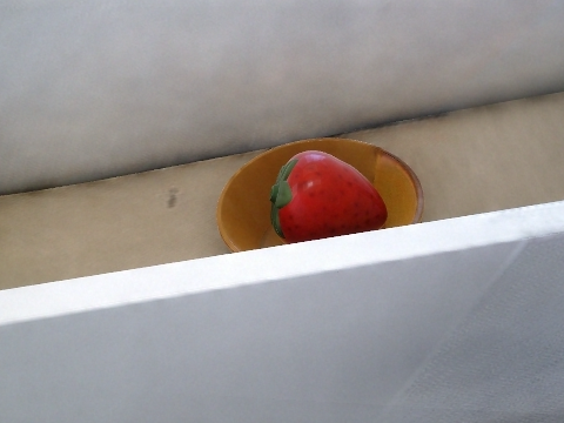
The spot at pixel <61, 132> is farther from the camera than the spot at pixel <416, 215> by 63 mm.
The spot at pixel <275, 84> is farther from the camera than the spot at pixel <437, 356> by 115 mm.
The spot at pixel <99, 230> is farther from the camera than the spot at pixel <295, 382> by 109 mm.
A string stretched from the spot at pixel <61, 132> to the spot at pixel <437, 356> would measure 203 mm.
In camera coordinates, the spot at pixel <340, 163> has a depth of 376 mm.
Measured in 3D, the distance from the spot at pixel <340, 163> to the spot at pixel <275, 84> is 69 mm.
